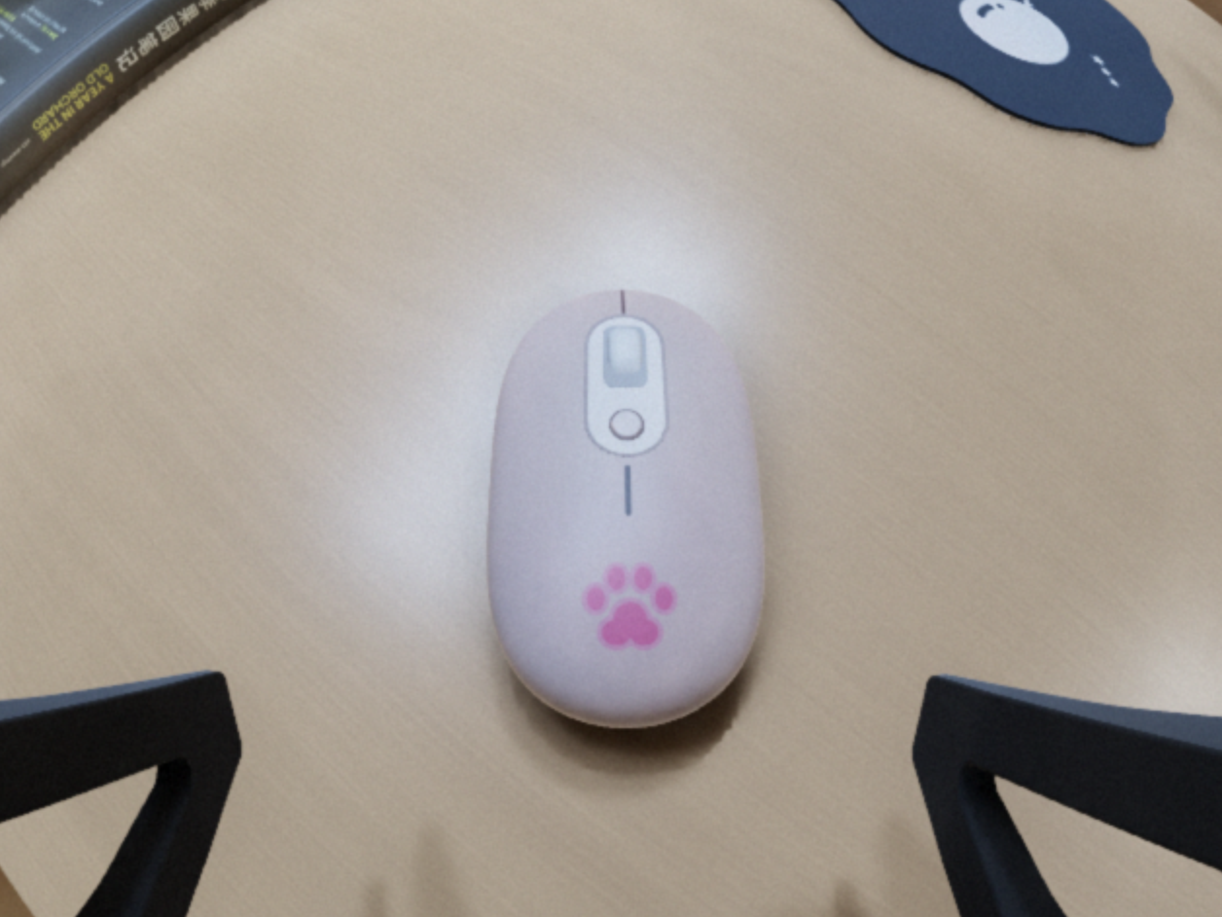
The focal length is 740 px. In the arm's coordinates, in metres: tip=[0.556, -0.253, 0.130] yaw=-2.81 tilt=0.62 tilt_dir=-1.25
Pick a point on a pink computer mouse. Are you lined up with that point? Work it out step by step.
Pink computer mouse: pixel (637, 382)
Where the gripper would land, going straight down: (580, 738)
Offset right in the picture ≈ 0.013 m
Offset up in the picture ≈ 0.075 m
Picture right, in the arm's axes = (cos(yaw), sin(yaw)) = (cos(-2.81), sin(-2.81)) = (-0.946, -0.326)
Picture up, in the arm's axes = (-sin(yaw), cos(yaw)) = (0.326, -0.946)
Move = offset right × picture right + offset up × picture up = 0.013 × (-0.946, -0.326) + 0.075 × (0.326, -0.946) = (0.012, -0.075) m
Goal = tip + move = (0.556, -0.253) + (0.012, -0.075) = (0.568, -0.328) m
Distance to move = √(0.012² + (-0.075)²) = 0.076 m
Lined up (within 0.02 m)? 0.076 ≥ 0.02, so no
